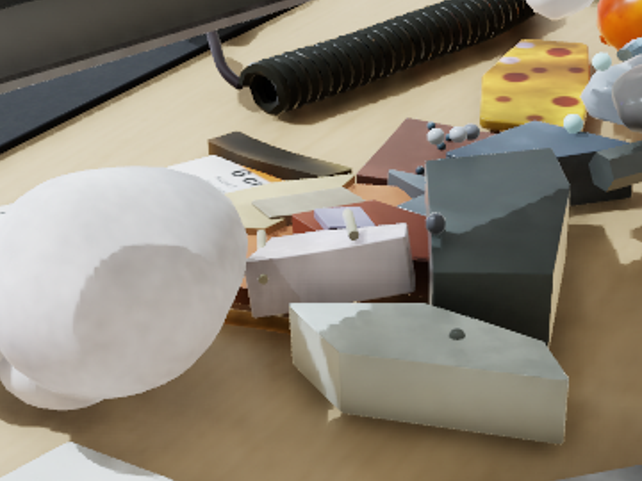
What distance separates the pale rectangular block near (350, 277) from the camera? No need to be exact. -> 13 inches from the camera.
depth of the pale grey angular block near (387, 371)
No need to be exact. -> About 11 inches.
What distance separates the spot at pixel (248, 159) from the camera? No need to be exact. -> Around 16 inches.
If I'm looking through this camera, how far away is the spot at pixel (186, 186)? No need to be exact. -> Approximately 12 inches.
Distance from camera: which is greater, the spot at pixel (38, 8) or the spot at pixel (63, 442)? -> I'd go with the spot at pixel (63, 442).
What distance is the spot at pixel (197, 2) from the camera at? No need to be exact. -> I'd estimate 11 inches.
How far does the camera sit from the spot at pixel (250, 8)? No need to be exact. -> It's roughly 11 inches from the lens.
Judging from the image, how far is the pale rectangular block near (350, 277) from the spot at pixel (197, 2)? No need to be exact. -> roughly 3 inches
